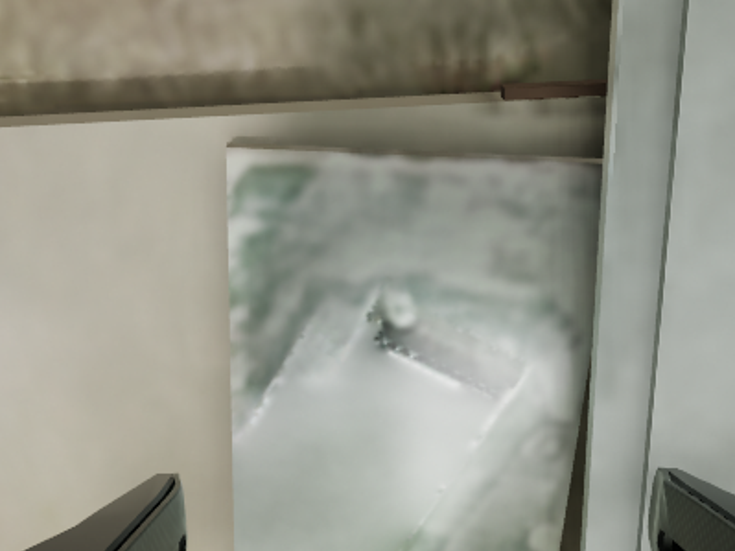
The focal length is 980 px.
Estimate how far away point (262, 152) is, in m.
0.18
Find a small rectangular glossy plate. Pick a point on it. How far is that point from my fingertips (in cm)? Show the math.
Where the fingertips would meet: at (421, 511), depth ~ 17.4 cm
Small rectangular glossy plate: at (439, 336), depth ~ 19.9 cm
Ahead = object depth - fingertip depth = 19.9 - 17.4 = 2.5 cm
Right of the fingertips ~ 0.5 cm
Down from the fingertips ~ -3.0 cm
Total distance = sqrt(ahead**2 + right**2 + down**2) = sqrt(2.5**2 + 0.5**2 + (-3.0)**2) = 3.9 cm
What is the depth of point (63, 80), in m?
0.19
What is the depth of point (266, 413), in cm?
20.4
